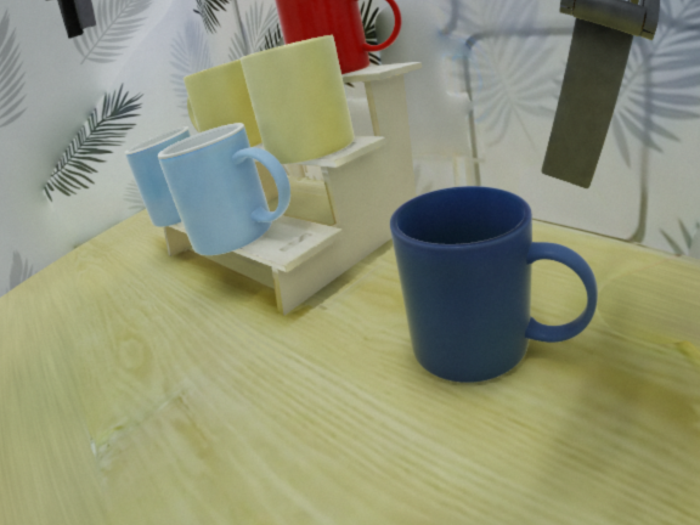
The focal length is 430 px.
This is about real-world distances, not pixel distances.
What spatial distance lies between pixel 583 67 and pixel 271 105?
248 mm

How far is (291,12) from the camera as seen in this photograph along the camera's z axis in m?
0.358

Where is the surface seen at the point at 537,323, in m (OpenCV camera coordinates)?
(0.115, 0.037, 0.248)

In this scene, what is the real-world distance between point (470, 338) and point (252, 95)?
25.5 centimetres

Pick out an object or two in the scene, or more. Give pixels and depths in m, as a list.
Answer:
- pale yellow mug [310,97]: 0.322 m
- navy blue mug [438,237]: 0.281 m
- wooden tiered shelf [373,168]: 0.395 m
- red mug [308,11]: 0.352 m
- light blue mug [225,178]: 0.338 m

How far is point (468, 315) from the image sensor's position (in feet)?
0.727

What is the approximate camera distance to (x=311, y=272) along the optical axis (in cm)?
37.0

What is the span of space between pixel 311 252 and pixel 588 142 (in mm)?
230

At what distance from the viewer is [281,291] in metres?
0.350

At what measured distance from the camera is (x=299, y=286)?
1.192ft

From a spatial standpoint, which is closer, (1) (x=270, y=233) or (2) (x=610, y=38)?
(2) (x=610, y=38)

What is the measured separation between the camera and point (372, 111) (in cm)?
38.3

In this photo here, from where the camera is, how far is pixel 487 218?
0.872 feet

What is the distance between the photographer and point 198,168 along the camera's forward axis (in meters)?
0.327

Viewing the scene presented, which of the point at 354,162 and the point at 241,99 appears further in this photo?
the point at 241,99

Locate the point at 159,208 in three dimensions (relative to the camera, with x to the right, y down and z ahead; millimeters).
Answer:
(-215, -63, 459)

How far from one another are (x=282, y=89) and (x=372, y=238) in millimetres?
167

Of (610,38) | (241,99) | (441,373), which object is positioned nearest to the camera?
(610,38)
